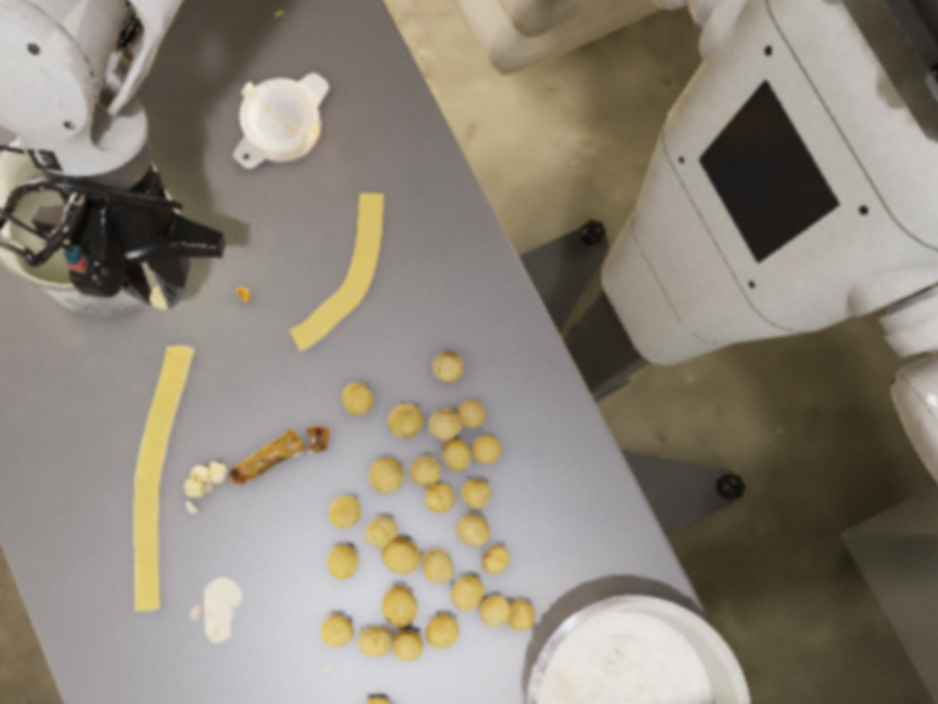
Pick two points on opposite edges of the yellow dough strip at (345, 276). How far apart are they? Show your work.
Real size: about 18.6 cm
Edge pixels: (310, 346), (383, 202)
Size in the image = sqrt((383 - 310)^2 + (346 - 202)^2) = 161 px
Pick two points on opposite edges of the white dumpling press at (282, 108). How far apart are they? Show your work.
Real size: about 9.4 cm
Edge pixels: (275, 160), (287, 79)
Size in the image = sqrt((287 - 275)^2 + (160 - 79)^2) = 82 px
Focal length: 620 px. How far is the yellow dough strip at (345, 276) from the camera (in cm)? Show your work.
Depth = focal length * real size / size in the image = 620 * 18.6 / 161 = 71.6 cm
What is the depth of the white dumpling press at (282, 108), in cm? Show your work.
Depth = focal length * real size / size in the image = 620 * 9.4 / 82 = 71.1 cm
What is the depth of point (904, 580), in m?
1.461
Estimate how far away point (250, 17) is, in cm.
74.5
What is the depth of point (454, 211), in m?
0.714
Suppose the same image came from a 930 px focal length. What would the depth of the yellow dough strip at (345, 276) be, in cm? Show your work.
Depth = focal length * real size / size in the image = 930 * 18.6 / 161 = 107.4 cm
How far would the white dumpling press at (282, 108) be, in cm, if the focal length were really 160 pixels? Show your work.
Depth = focal length * real size / size in the image = 160 * 9.4 / 82 = 18.3 cm
